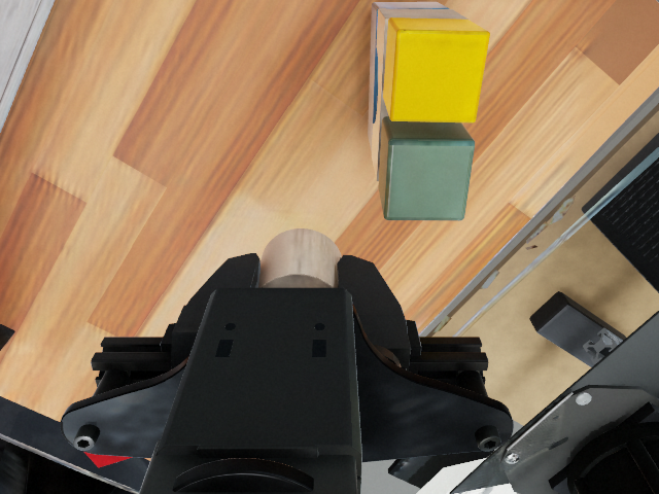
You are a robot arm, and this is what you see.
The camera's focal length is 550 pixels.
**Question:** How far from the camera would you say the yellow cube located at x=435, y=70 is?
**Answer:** about 168 millimeters

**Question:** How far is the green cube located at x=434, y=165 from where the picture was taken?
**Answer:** about 184 millimeters

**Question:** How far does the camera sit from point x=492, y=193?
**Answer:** about 285 millimeters

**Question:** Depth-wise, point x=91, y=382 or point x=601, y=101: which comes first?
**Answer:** point x=601, y=101

